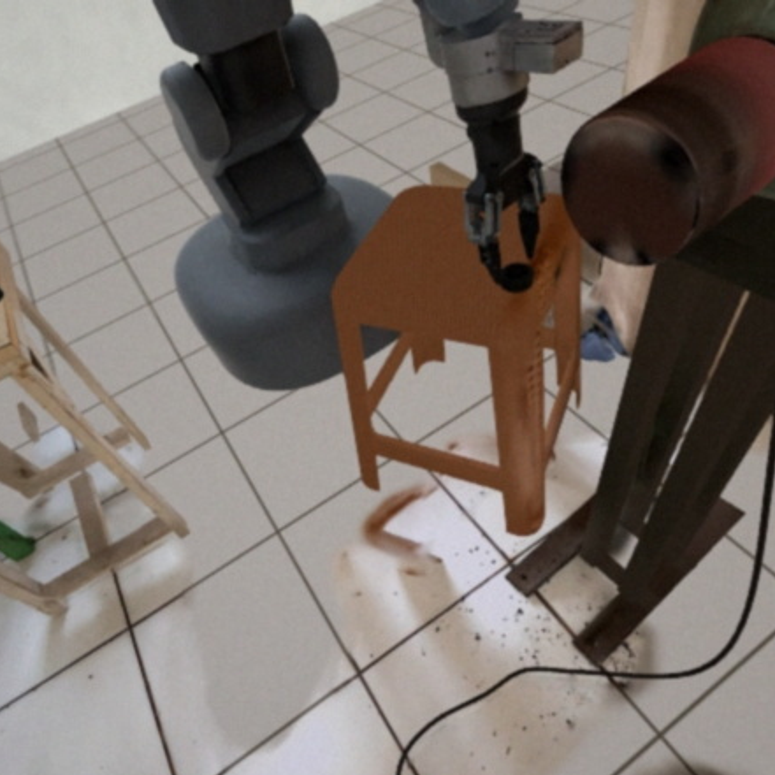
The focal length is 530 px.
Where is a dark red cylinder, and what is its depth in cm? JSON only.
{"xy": [630, 167], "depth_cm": 25.5}
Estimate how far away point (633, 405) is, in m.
0.572
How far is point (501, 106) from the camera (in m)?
0.494
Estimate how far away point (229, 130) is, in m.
0.904
